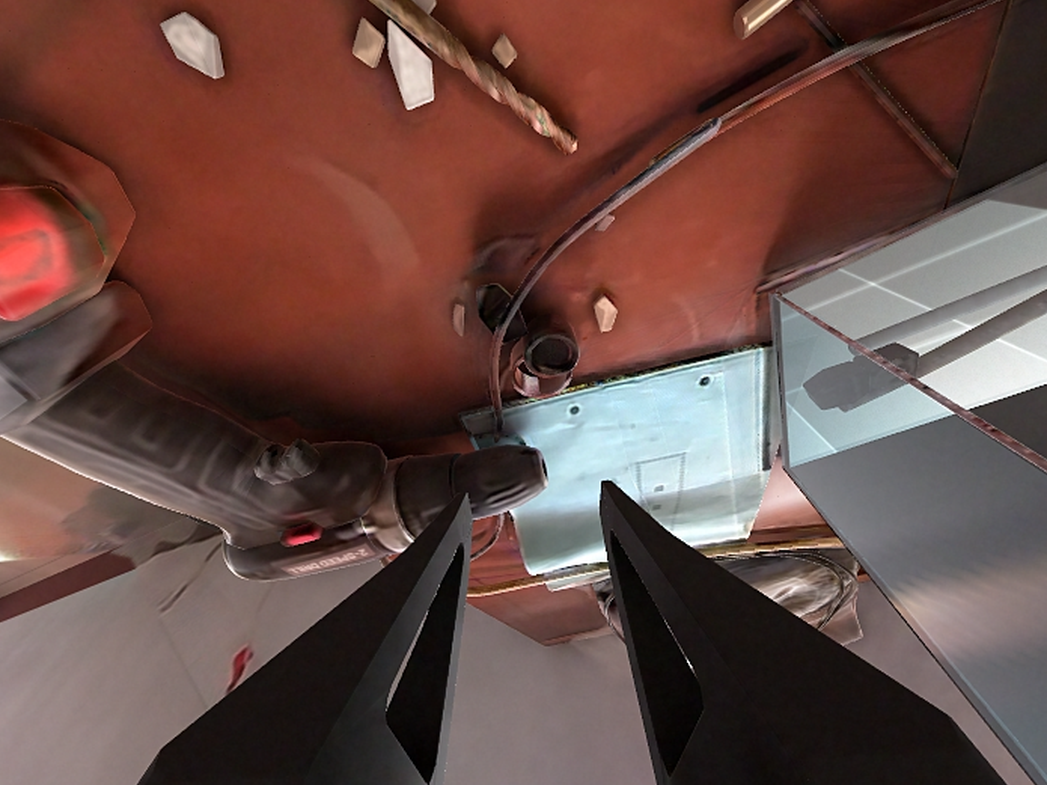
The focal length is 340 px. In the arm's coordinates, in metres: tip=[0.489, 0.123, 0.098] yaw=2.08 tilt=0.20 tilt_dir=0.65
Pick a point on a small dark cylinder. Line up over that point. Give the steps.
Small dark cylinder: pixel (543, 354)
Going straight down, the gripper lands at: (524, 361)
Gap right in the image: about 0.009 m
Gap up in the image: about 0.014 m
Image right, in the arm's axes = (cos(yaw), sin(yaw)) = (cos(2.08), sin(2.08)) = (-0.487, 0.873)
Image up, in the arm's axes = (-sin(yaw), cos(yaw)) = (-0.873, -0.487)
Move = gap right * image right + gap up * image up = 0.009 * (-0.487, 0.873) + 0.014 * (-0.873, -0.487) = (-0.017, 0.001) m
Goal = tip + move = (0.489, 0.123) + (-0.017, 0.001) = (0.472, 0.124) m
Distance to move = sqrt((-0.017)^2 + 0.001^2) = 0.017 m
Already lined up (within 0.02 m)? 0.017 < 0.02, so yes
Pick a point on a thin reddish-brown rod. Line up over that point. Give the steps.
Thin reddish-brown rod: pixel (856, 68)
Going straight down, the gripper lands at: (524, 361)
Gap right in the image: about 0.110 m
Gap up in the image: about 0.101 m
Image right, in the arm's axes = (cos(yaw), sin(yaw)) = (cos(2.08), sin(2.08)) = (-0.487, 0.873)
Image up, in the arm's axes = (-sin(yaw), cos(yaw)) = (-0.873, -0.487)
Move = gap right * image right + gap up * image up = 0.110 * (-0.487, 0.873) + 0.101 * (-0.873, -0.487) = (-0.142, 0.047) m
Goal = tip + move = (0.489, 0.123) + (-0.142, 0.047) = (0.347, 0.170) m
Distance to move = sqrt((-0.142)^2 + 0.047^2) = 0.150 m
Already lined up (within 0.02 m)? 0.150 >= 0.02, so no
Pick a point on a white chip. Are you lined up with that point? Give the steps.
White chip: pixel (415, 82)
Going straight down, the gripper lands at: (524, 361)
Gap right in the image: about -0.026 m
Gap up in the image: about 0.105 m
Image right, in the arm's axes = (cos(yaw), sin(yaw)) = (cos(2.08), sin(2.08)) = (-0.487, 0.873)
Image up, in the arm's axes = (-sin(yaw), cos(yaw)) = (-0.873, -0.487)
Move = gap right * image right + gap up * image up = -0.026 * (-0.487, 0.873) + 0.105 * (-0.873, -0.487) = (-0.079, -0.074) m
Goal = tip + move = (0.489, 0.123) + (-0.079, -0.074) = (0.410, 0.049) m
Distance to move = sqrt((-0.079)^2 + (-0.074)^2) = 0.108 m
Lined up (within 0.02 m)? 0.108 >= 0.02, so no
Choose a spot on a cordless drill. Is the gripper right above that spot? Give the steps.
Cordless drill: pixel (161, 445)
Going straight down, the gripper lands at: (524, 361)
Gap right in the image: about -0.152 m
Gap up in the image: about 0.001 m
Image right, in the arm's axes = (cos(yaw), sin(yaw)) = (cos(2.08), sin(2.08)) = (-0.487, 0.873)
Image up, in the arm's axes = (-sin(yaw), cos(yaw)) = (-0.873, -0.487)
Move = gap right * image right + gap up * image up = -0.152 * (-0.487, 0.873) + 0.001 * (-0.873, -0.487) = (0.073, -0.133) m
Goal = tip + move = (0.489, 0.123) + (0.073, -0.133) = (0.562, -0.010) m
Distance to move = sqrt(0.073^2 + (-0.133)^2) = 0.152 m
Lined up (within 0.02 m)? 0.152 >= 0.02, so no
